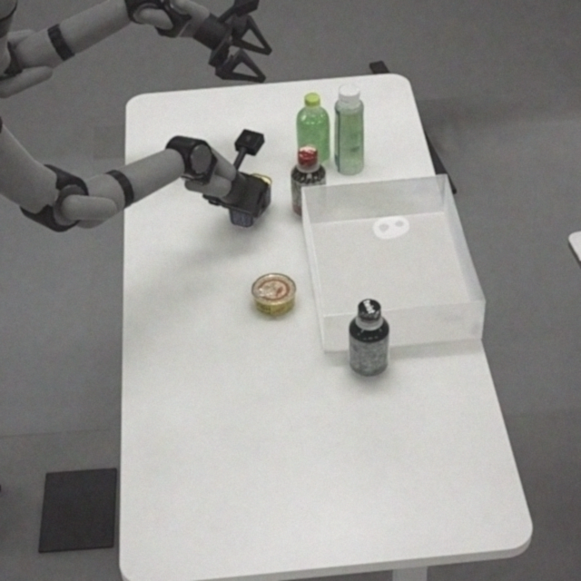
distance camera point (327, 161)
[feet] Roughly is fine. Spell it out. Eight feet
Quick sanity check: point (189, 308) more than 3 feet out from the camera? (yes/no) Yes
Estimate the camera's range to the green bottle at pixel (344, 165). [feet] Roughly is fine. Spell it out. Eight feet
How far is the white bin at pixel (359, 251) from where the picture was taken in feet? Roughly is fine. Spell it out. Seven feet
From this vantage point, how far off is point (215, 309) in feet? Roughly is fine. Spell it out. Seven feet
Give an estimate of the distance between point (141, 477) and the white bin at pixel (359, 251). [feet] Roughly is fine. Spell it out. Two feet
